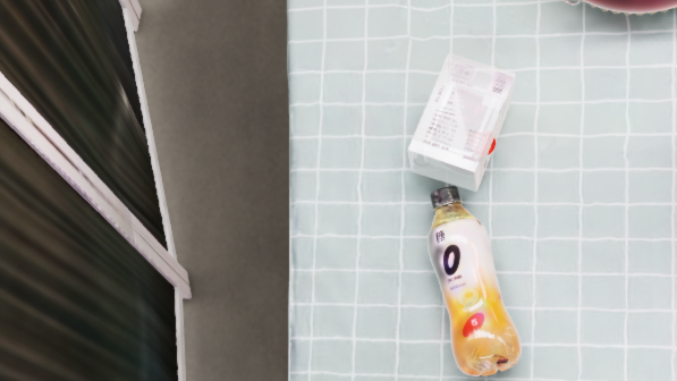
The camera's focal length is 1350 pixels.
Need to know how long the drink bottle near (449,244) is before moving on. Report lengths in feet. 0.6 feet
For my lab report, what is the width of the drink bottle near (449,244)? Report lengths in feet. 0.2 feet
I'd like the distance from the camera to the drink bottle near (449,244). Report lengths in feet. 4.7 feet
